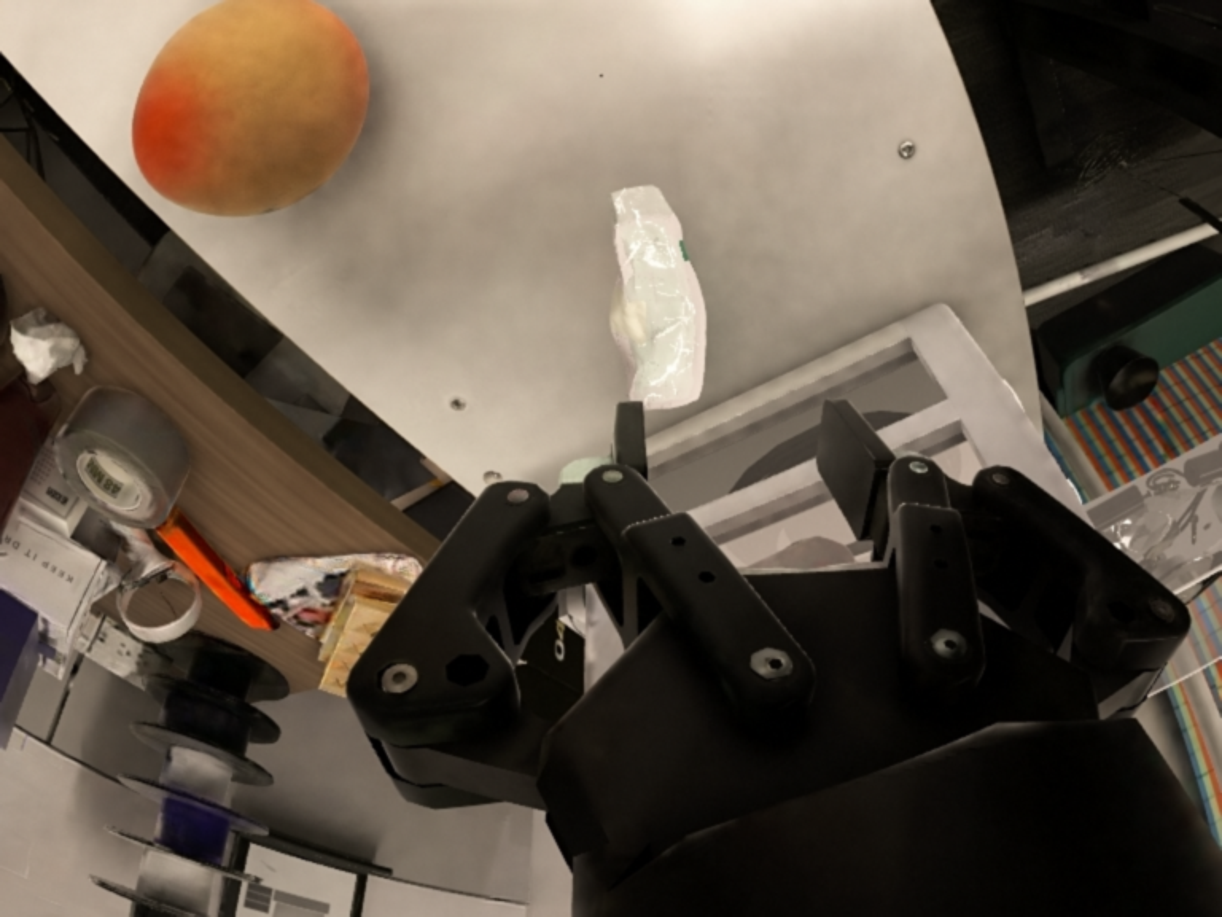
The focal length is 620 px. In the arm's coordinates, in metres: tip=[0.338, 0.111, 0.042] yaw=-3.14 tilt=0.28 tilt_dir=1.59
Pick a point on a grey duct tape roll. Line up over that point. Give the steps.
Grey duct tape roll: at (91, 452)
Spot straight below the gripper: (697, 286)
Error right in the picture ≈ -0.417 m
Error up in the picture ≈ -0.111 m
Picture right, in the arm's axes = (cos(yaw), sin(yaw)) = (cos(-3.14), sin(-3.14)) = (-1.000, -0.002)
Picture up, in the arm's axes = (-sin(yaw), cos(yaw)) = (0.002, -1.000)
Move = error right * picture right + error up * picture up = -0.417 * (-1.000, -0.002) + (-0.111) * (0.002, -1.000) = (0.417, 0.112) m
New position = tip + move = (0.338, 0.111) + (0.417, 0.112) = (0.755, 0.223) m
Length of the move = sqrt(0.417^2 + 0.112^2) = 0.432 m
Lined up to begin with (within 0.02 m)? 0.432 >= 0.02, so no
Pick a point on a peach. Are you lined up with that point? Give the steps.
Peach: at (285, 99)
Spot straight below the gripper: (697, 286)
Error right in the picture ≈ -0.117 m
Error up in the picture ≈ 0.093 m
Picture right, in the arm's axes = (cos(yaw), sin(yaw)) = (cos(-3.14), sin(-3.14)) = (-1.000, -0.002)
Picture up, in the arm's axes = (-sin(yaw), cos(yaw)) = (0.002, -1.000)
Move = error right * picture right + error up * picture up = -0.117 * (-1.000, -0.002) + 0.093 * (0.002, -1.000) = (0.117, -0.093) m
New position = tip + move = (0.338, 0.111) + (0.117, -0.093) = (0.455, 0.018) m
Length of the move = sqrt(0.117^2 + (-0.093)^2) = 0.149 m
Lined up (within 0.02 m)? 0.149 >= 0.02, so no
